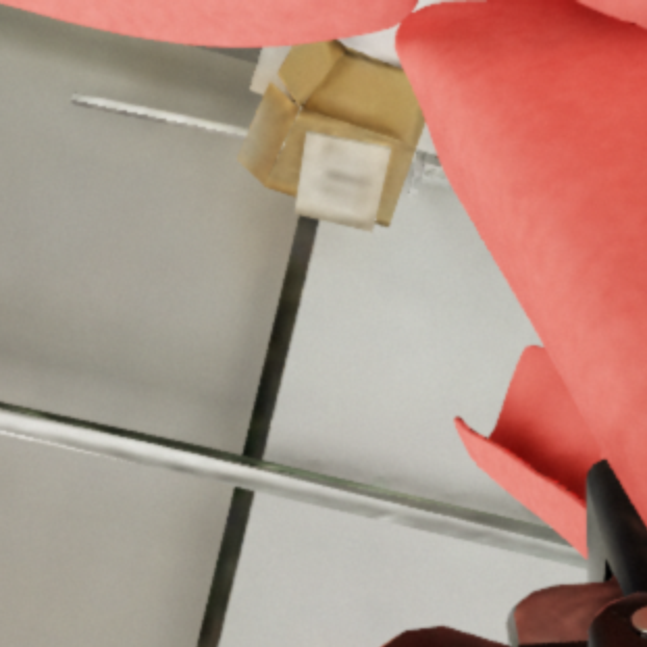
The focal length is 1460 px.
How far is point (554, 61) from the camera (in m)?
0.144
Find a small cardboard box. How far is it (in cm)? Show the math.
Location: (325, 167)
Edges: (260, 102), (409, 166)
Size in pixels = sqrt((409 - 260)^2 + (166 - 102)^2) = 162 px
Actual size ≈ 20.8 cm
Distance = focal length * actual size / size in pixels = 1460 * 20.8 / 162 = 187.5 cm
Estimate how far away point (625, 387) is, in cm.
11.8
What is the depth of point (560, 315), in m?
0.127
